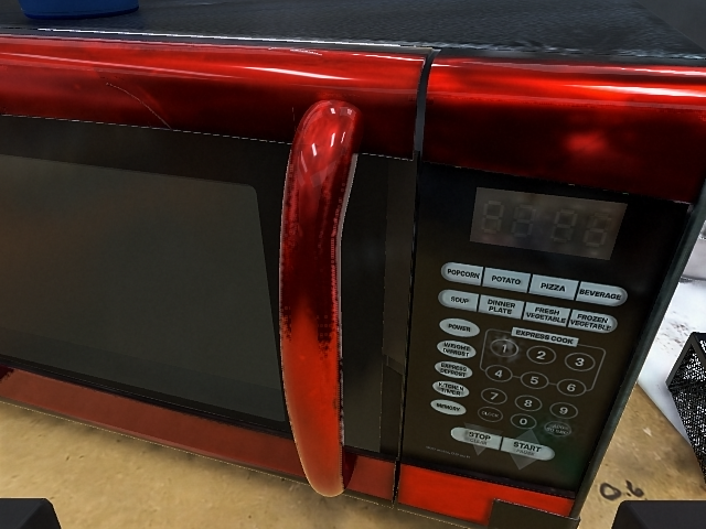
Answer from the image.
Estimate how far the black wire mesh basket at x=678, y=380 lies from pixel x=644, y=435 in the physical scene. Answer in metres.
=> 0.066m
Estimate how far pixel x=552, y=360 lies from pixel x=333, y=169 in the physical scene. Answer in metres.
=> 0.131m
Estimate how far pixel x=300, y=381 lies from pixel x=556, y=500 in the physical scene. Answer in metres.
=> 0.160m
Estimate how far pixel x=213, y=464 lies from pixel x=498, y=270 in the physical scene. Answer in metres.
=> 0.272m
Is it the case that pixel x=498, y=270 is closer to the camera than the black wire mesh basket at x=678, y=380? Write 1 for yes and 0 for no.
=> 1
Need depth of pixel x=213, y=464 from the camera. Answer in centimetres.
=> 37.0cm
